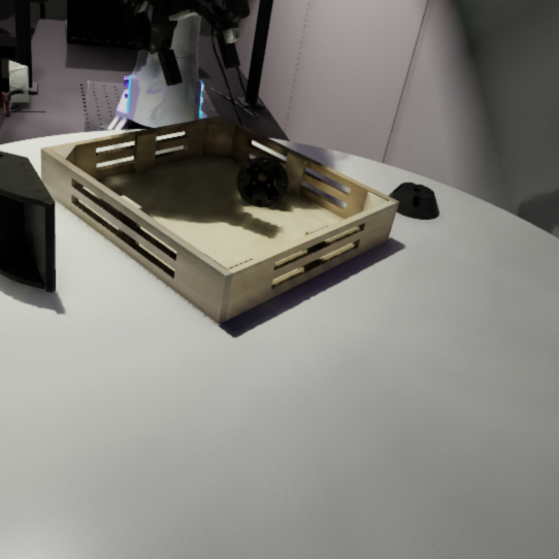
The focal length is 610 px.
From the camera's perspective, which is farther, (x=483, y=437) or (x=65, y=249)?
(x=65, y=249)

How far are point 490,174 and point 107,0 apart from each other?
1.160 metres

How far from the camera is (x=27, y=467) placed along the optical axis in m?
0.389

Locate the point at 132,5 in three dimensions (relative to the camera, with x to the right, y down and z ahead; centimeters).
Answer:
(-15.9, -29.6, 63.6)

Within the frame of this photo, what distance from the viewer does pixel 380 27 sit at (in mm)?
2335

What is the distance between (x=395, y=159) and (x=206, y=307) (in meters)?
1.813

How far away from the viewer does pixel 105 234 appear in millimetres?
624

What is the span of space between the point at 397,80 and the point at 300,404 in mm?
1959

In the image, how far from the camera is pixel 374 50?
93.66 inches

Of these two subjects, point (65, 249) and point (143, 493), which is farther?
point (65, 249)

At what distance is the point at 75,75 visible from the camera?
1.489 metres

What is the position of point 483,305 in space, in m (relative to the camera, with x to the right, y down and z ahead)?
(0.212, 0.027, 0.647)

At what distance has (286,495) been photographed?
0.408 metres

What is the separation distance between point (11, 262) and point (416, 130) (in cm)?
176.4

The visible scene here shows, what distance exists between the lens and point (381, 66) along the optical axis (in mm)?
2330

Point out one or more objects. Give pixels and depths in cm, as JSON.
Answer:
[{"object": "black angular support", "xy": [31, 242], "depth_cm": 56.0}, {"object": "black tapered disc", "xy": [419, 203], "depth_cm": 80.1}, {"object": "wooden box", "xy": [234, 267], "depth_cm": 52.8}]

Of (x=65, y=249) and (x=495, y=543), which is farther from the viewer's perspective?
(x=65, y=249)

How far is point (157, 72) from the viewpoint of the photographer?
44.43 inches
